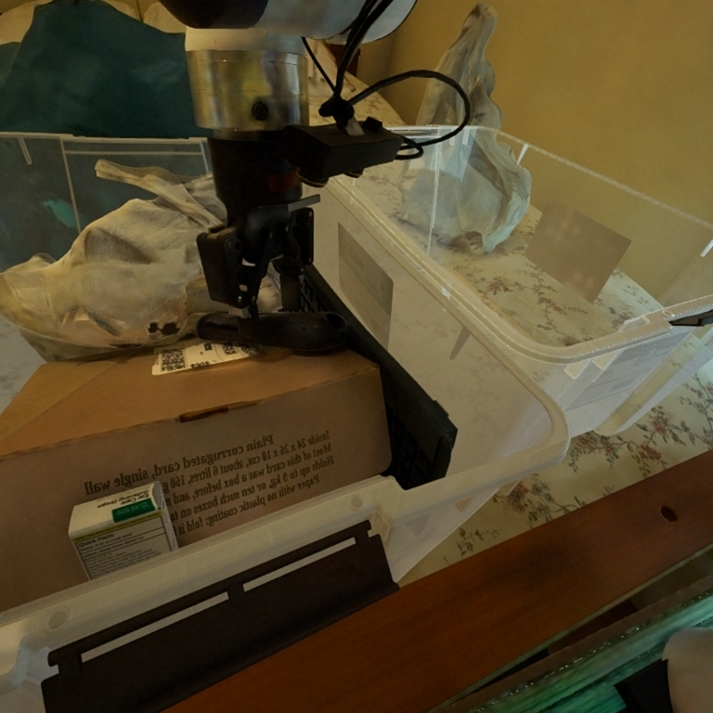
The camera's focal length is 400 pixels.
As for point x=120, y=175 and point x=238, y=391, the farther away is point x=120, y=175.
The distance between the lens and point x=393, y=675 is 25 cm.
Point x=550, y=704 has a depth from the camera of 33 cm.
